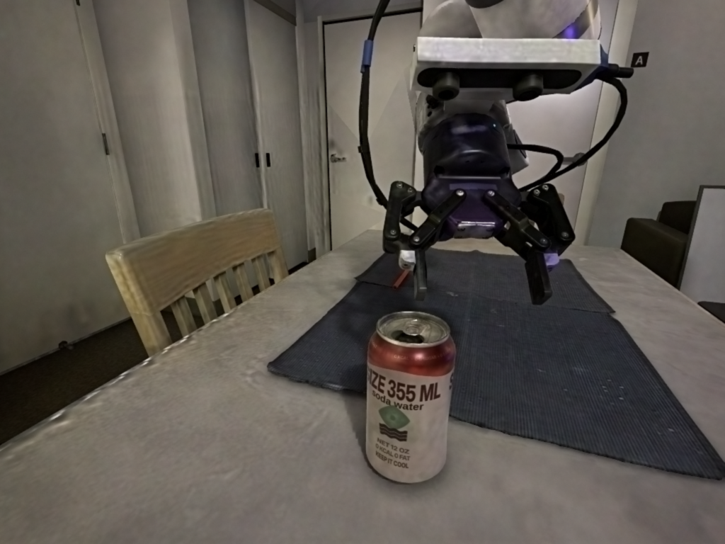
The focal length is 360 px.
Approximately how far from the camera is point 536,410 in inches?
14.00

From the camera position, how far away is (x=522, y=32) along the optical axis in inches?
12.17

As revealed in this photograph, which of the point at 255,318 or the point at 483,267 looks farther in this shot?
the point at 483,267

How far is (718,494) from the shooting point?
0.889 feet

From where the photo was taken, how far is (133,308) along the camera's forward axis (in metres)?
0.479

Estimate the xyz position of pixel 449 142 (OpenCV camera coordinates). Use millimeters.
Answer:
(74, -111, 305)

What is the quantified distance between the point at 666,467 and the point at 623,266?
0.677 meters

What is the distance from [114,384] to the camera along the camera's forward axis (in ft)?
1.296

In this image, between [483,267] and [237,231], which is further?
[483,267]

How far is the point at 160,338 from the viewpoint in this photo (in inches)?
19.69

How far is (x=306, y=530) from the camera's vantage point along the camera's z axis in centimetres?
24.3

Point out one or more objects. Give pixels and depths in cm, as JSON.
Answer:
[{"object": "chair", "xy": [144, 276], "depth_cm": 49.2}, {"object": "can", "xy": [410, 394], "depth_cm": 24.5}]

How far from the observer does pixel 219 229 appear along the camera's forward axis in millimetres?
677

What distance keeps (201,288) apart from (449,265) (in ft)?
1.725

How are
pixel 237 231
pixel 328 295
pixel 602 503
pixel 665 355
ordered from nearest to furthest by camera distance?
1. pixel 602 503
2. pixel 665 355
3. pixel 328 295
4. pixel 237 231

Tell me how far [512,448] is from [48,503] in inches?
14.36

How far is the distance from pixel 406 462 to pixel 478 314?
35.0cm

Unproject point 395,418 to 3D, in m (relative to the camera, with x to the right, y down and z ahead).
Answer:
(0.023, 0.104, 0.254)
